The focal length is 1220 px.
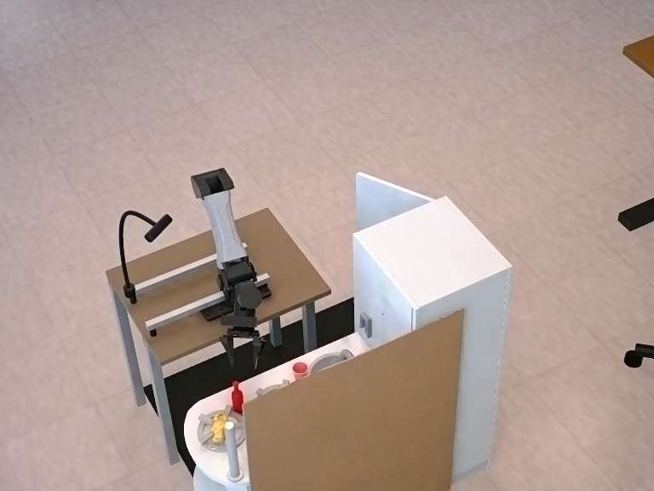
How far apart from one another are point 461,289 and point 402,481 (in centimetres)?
71.8

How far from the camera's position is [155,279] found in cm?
341.1

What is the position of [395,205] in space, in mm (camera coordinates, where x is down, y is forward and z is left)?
(-112, 3378, -189)

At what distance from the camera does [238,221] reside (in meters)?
3.64

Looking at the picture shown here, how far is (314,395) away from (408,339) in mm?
273

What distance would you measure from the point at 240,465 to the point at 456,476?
0.81m

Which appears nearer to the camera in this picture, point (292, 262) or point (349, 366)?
point (349, 366)

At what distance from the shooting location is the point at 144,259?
353.9 centimetres

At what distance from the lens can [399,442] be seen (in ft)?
10.94

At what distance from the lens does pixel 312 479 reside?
10.603ft

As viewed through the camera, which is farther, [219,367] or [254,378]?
[219,367]

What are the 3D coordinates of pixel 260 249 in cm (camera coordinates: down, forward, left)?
(1.1, 355.5, 19.4)

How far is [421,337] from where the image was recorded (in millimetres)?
3068

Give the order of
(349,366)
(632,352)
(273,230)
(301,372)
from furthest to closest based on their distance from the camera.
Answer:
(632,352)
(273,230)
(301,372)
(349,366)

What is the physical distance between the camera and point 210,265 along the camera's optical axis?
347.0 centimetres

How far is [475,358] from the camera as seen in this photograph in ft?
10.75

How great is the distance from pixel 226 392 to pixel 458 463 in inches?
29.84
